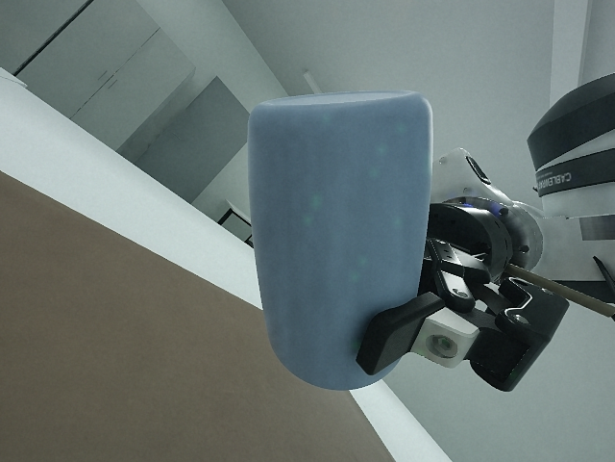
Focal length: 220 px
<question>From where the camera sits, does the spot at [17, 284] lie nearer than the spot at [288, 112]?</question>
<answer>no</answer>
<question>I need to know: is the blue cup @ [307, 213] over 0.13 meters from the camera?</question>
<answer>no</answer>
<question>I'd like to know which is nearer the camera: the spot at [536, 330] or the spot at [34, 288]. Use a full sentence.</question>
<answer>Between the spot at [536, 330] and the spot at [34, 288], the one more in the foreground is the spot at [536, 330].</answer>
